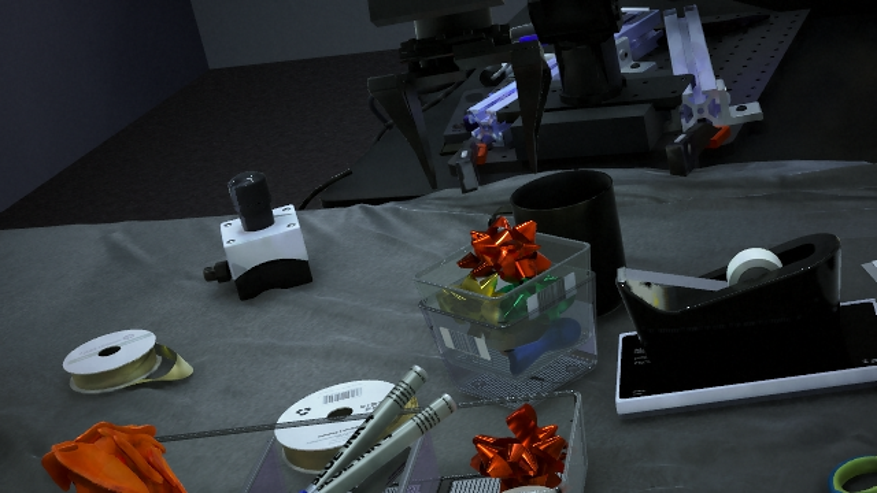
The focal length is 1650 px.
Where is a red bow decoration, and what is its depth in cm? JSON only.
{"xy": [513, 460], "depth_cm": 107.9}
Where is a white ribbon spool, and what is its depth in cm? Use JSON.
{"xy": [95, 360], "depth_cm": 142.1}
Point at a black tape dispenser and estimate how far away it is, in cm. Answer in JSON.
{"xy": [802, 289], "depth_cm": 115.2}
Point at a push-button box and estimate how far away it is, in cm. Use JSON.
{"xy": [261, 260], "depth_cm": 151.6}
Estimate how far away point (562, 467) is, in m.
1.092
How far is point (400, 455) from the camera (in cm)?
111.2
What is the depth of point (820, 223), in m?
1.408
